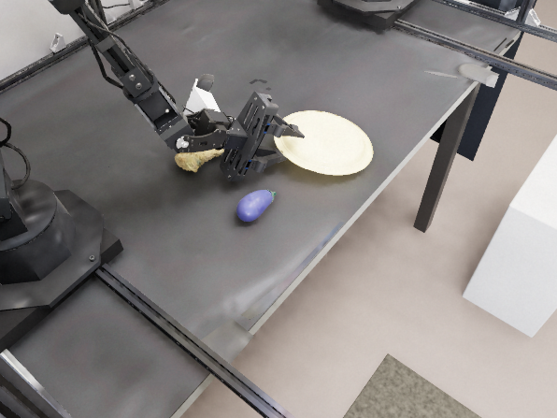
### From where this photo was taken, how far away is the oval plate seen at (330, 141)? (in m) No need to be exact. Leave out the unit.
0.88

### How far does the oval plate seen at (330, 141) sit from the purple eggplant seen at (249, 205)? (in m) No need to be exact. Leave out the unit.
0.20

### Relative to the surface at (78, 207), how far back does the surface at (507, 200) sit? (in m) No need to be exact. Leave out the unit.
1.02

### Assess if the purple eggplant seen at (249, 205) is at a larger distance from the camera than the surface at (233, 81). (yes/no)
No.

### Say the depth of the surface at (484, 196). (in m) No need to be exact. Leave out the unit.
1.81

### Has the surface at (528, 325) got more than 3.1 meters of space between it and the camera? (yes/no)
No.

